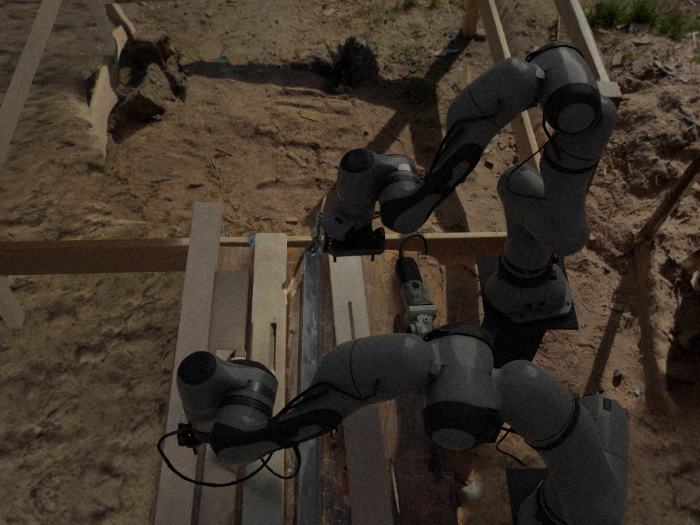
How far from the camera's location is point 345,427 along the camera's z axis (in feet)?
5.498

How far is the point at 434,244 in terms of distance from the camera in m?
2.612

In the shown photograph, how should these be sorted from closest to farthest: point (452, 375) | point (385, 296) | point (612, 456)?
point (452, 375) < point (612, 456) < point (385, 296)

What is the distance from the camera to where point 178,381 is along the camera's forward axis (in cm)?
130.6

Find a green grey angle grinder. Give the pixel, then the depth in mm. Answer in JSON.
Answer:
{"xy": [420, 307], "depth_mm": 1849}

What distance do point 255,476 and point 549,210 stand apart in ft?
2.802

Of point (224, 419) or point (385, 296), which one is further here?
point (385, 296)

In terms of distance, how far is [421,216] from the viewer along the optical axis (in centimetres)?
153.4

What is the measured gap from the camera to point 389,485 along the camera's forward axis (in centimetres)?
164.9

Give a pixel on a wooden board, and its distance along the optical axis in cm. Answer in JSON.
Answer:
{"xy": [226, 338], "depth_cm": 182.3}

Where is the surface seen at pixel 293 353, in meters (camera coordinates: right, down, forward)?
(-0.139, 0.226, 1.842)

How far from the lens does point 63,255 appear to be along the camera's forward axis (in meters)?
2.509

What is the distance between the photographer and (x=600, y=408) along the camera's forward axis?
133.9cm

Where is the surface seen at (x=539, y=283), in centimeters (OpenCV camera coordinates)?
(46.5, 5.1, 183.0)

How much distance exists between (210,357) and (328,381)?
9.41 inches

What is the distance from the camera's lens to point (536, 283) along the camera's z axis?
1.826 metres

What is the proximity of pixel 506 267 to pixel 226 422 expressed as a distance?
33.27 inches

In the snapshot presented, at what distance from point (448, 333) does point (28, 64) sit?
92.85 inches

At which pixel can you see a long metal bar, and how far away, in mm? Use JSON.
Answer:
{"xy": [311, 351], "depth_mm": 1842}

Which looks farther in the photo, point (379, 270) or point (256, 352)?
point (379, 270)
